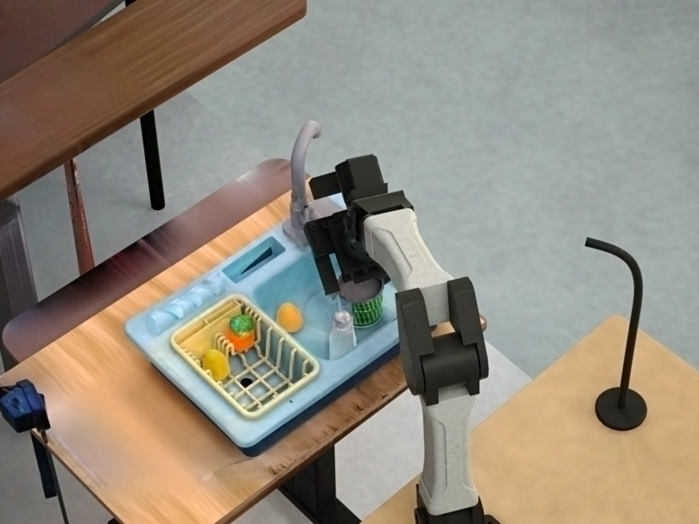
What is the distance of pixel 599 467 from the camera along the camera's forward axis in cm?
268.0

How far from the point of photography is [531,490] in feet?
8.717

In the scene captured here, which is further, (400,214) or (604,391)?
(604,391)

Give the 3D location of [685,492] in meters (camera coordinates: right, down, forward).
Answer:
(0.452, 0.310, 2.652)

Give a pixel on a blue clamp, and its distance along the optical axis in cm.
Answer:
[28, 407], 261.1 cm

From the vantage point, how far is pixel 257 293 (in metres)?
2.734

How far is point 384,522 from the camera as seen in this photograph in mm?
2626

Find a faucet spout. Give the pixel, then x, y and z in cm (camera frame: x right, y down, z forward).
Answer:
(310, 126), at (-5.4, -18.5, 270.4)

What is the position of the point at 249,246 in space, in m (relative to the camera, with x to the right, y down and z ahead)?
(-0.141, -0.021, 2.776)

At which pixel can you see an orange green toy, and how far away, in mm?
[245,335], 2668 mm

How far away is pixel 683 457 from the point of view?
2690mm

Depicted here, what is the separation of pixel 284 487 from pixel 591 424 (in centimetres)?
80.4

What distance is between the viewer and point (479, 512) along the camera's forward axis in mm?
2462

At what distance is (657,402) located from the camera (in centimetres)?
275.2

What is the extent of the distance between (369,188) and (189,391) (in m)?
0.365

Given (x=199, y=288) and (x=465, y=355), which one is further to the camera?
(x=199, y=288)

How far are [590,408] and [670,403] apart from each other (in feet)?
0.372

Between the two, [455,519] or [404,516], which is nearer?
[455,519]

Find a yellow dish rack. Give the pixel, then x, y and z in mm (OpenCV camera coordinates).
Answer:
[202, 331], at (-199, 94, 2670)

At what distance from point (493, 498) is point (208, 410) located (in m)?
0.403

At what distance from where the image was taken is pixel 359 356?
8.675 feet
